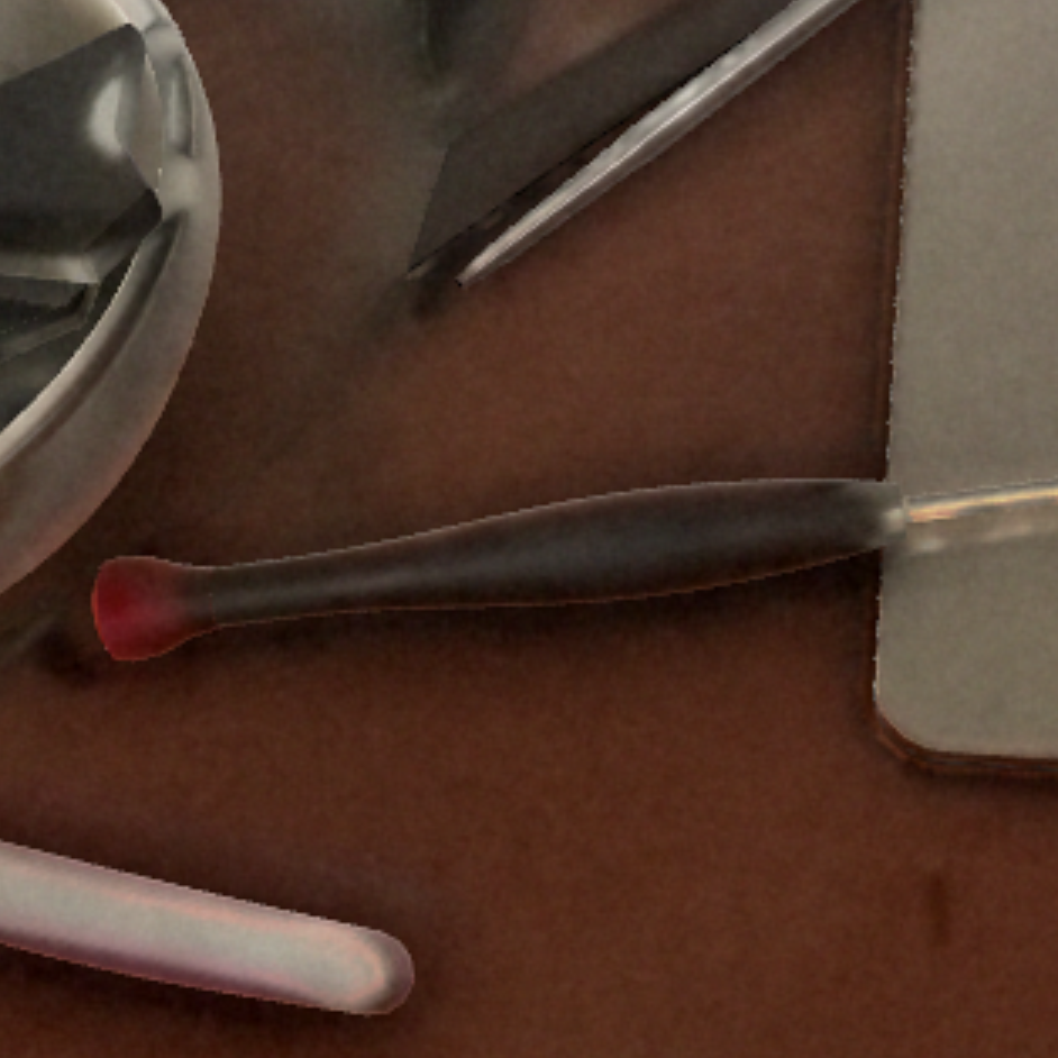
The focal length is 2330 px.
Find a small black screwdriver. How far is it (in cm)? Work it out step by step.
Location: (426, 571)
Endpoints: (615, 492), (628, 599)
Apparent size = √((628 − 615)² + (599 − 492)²) = 108 px
Real size ≈ 1.1 cm
Distance from the camera = focal length × real size ÷ apparent size = 2330 × 1.1 ÷ 108 = 23.7 cm
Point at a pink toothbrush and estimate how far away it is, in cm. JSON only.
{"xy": [163, 945], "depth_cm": 22.5}
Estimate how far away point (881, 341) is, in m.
0.258
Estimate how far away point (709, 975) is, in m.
0.219
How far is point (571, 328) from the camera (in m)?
0.270
